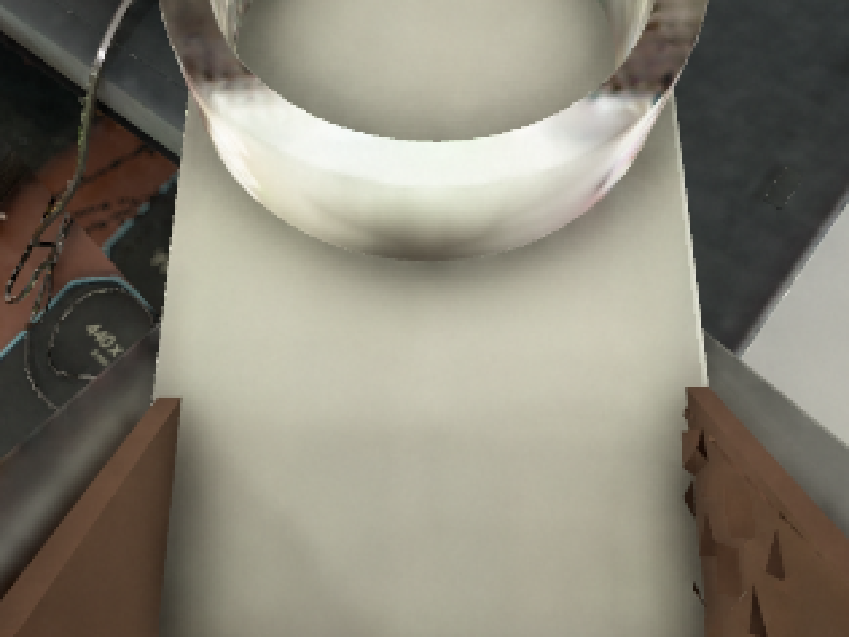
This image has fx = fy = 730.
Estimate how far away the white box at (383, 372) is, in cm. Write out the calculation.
Real span ≈ 4.6 cm
Edge pixels: (155, 372), (706, 372)
Span in the image = 706 - 155 = 551 px
Distance from the camera = focal length · real span / span in the image = 730 · 4.6 / 551 = 6.1 cm
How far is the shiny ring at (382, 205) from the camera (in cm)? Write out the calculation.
Real span ≈ 3.8 cm
Edge pixels: (182, 71), (681, 71)
Span in the image = 681 - 182 = 499 px
Distance from the camera = focal length · real span / span in the image = 730 · 3.8 / 499 = 5.6 cm
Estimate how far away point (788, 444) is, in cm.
4.9
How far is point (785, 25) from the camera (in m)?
0.198
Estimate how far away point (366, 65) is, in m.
0.070
